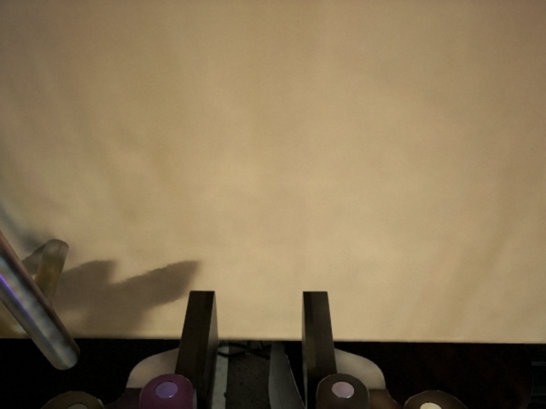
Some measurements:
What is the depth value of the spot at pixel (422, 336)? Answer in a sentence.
The camera sees the spot at pixel (422, 336) at a depth of 285 mm.

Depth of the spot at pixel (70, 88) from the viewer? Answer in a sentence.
The spot at pixel (70, 88) appears at a camera distance of 160 mm.

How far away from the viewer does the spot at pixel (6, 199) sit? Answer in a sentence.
The photo places the spot at pixel (6, 199) at a depth of 201 mm.

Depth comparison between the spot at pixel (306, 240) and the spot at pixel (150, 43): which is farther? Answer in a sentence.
Seen from the camera, of the spot at pixel (306, 240) and the spot at pixel (150, 43) the further one is the spot at pixel (306, 240).

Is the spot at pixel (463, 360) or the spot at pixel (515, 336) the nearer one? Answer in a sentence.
Depth-wise, of the spot at pixel (463, 360) and the spot at pixel (515, 336), the nearer is the spot at pixel (515, 336).

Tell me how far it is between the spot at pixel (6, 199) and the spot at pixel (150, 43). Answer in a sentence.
The 3D distance between the spot at pixel (6, 199) and the spot at pixel (150, 43) comes to 92 mm.

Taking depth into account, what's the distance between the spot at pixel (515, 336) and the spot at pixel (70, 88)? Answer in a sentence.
From the spot at pixel (515, 336) to the spot at pixel (70, 88) it is 241 mm.

